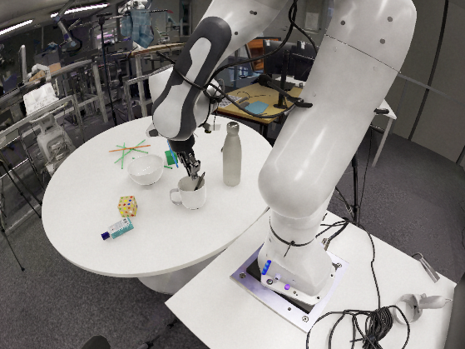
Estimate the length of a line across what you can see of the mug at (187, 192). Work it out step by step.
Physical size ≈ 12.1 cm
Endpoints: (169, 192), (206, 192)
Size in the image = 206 - 169 = 37 px
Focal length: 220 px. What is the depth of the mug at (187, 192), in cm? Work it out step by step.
Distance from the camera = focal length * physical size / size in the image = 220 * 12.1 / 37 = 71.9 cm
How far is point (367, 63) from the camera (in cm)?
19.5
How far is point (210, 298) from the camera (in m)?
0.515
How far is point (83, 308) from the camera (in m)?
0.979
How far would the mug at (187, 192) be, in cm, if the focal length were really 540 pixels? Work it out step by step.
Distance from the camera = focal length * physical size / size in the image = 540 * 12.1 / 37 = 176.6 cm
